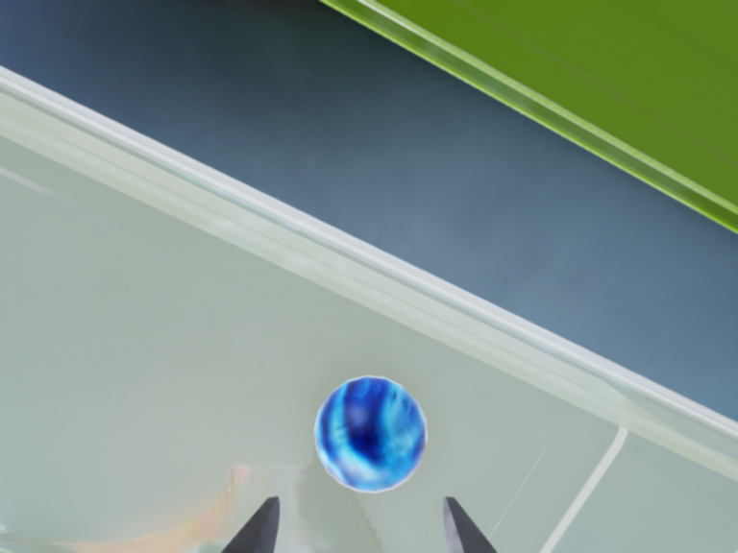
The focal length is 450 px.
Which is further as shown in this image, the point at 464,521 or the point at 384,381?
the point at 384,381

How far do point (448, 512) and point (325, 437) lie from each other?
32 millimetres

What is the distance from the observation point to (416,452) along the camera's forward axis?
105 mm

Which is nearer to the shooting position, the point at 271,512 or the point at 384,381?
the point at 271,512

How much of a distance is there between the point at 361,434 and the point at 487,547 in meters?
0.035

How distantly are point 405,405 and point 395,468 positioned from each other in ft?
0.047

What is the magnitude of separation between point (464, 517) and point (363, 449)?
0.026 metres

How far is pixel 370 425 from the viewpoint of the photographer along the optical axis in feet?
0.332

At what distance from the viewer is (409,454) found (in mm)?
104

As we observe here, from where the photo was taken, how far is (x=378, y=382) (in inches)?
4.21

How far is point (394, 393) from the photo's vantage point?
105mm

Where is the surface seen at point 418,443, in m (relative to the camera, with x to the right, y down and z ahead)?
(0.012, 0.039, 0.105)

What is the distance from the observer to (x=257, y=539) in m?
0.077

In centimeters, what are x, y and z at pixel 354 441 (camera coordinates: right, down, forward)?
(-0.3, 3.7, 10.1)

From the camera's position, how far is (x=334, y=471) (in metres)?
0.105

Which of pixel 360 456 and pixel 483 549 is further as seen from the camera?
pixel 360 456

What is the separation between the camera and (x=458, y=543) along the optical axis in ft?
0.256
